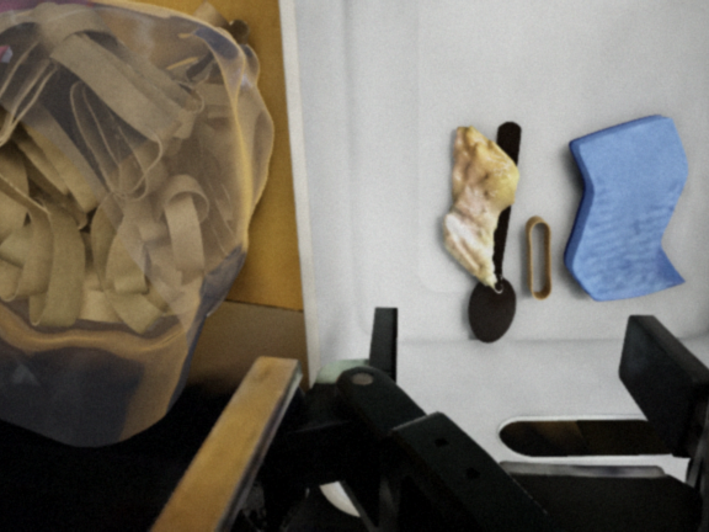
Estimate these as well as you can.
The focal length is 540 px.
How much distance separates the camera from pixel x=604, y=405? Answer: around 0.318 m
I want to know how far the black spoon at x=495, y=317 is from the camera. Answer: around 0.367 m
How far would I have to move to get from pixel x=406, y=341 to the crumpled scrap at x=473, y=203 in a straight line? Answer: around 0.116 m
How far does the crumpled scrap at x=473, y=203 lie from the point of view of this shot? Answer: around 0.346 m
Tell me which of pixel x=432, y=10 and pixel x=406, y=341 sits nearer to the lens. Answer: pixel x=432, y=10
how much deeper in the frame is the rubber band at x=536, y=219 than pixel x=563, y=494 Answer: around 0.258 m
